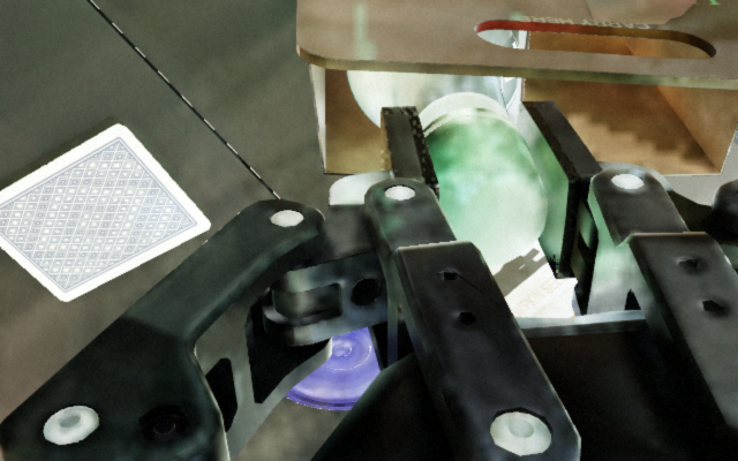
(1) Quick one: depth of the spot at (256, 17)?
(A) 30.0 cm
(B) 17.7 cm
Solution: A
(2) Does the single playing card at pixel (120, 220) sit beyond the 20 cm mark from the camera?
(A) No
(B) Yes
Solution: B
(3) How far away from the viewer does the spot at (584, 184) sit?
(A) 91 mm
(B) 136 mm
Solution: B
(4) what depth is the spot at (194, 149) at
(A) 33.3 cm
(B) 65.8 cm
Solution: A
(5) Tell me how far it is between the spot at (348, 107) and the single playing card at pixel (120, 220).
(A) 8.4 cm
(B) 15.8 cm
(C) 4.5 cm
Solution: B
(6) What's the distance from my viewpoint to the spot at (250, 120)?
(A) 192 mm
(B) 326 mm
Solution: B
